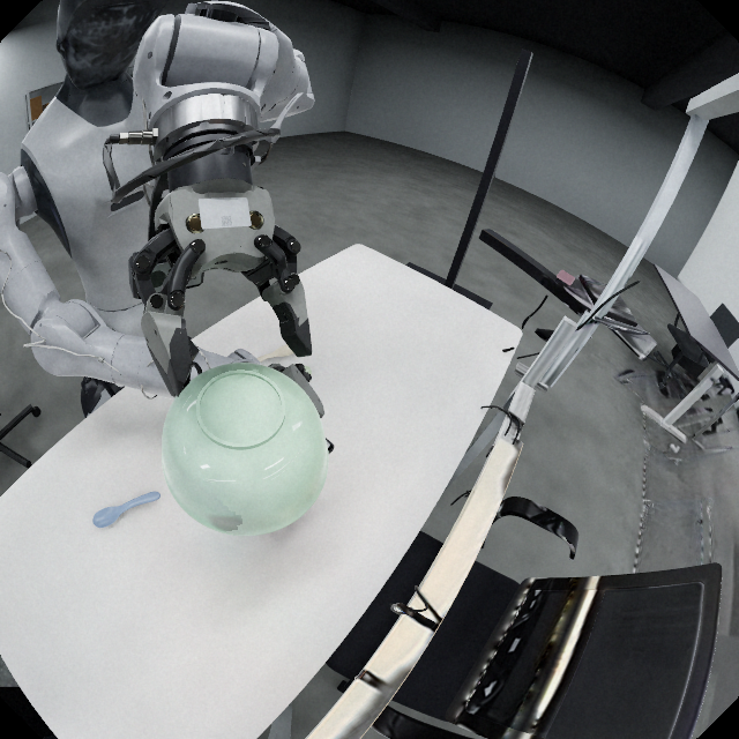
Tell me the distance from the camera to the green bowl located at [252, 437].
Approximately 216 millimeters

What distance is point [141, 631] from the camera at?
Approximately 358 millimeters

what depth is the blue spoon located at [103, 520] at
Approximately 466 millimeters

From this vantage point, how far off is point [251, 602]?
Approximately 451 millimeters

